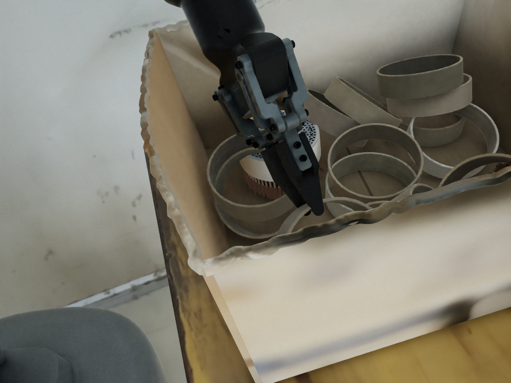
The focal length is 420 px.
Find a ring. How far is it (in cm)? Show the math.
Position in the image: (342, 167)
Edges: (334, 163), (414, 171)
Size in pixels = sqrt((414 - 334)^2 + (171 - 163)^2) = 80 px
True size: about 8.1 cm
Distance from the camera = focal length * true size / size in pixels = 420 * 8.1 / 80 = 42.5 cm
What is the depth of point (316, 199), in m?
0.302
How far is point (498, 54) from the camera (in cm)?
44.7
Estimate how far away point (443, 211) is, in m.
0.224
